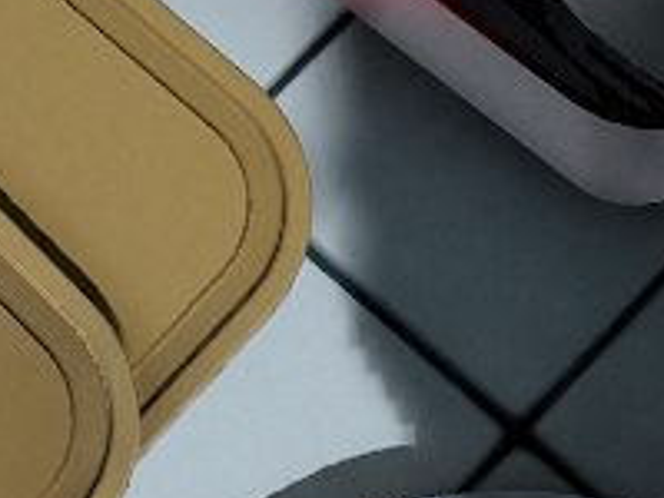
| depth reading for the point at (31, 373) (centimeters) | 44.1 |
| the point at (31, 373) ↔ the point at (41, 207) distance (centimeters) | 3.6 |
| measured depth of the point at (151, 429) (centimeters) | 44.7 |
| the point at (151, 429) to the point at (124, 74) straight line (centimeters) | 7.2 |
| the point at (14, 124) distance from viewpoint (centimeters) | 46.0 |
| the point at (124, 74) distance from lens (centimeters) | 46.4 |
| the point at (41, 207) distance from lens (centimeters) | 45.7 |
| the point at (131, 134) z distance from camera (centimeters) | 46.1 |
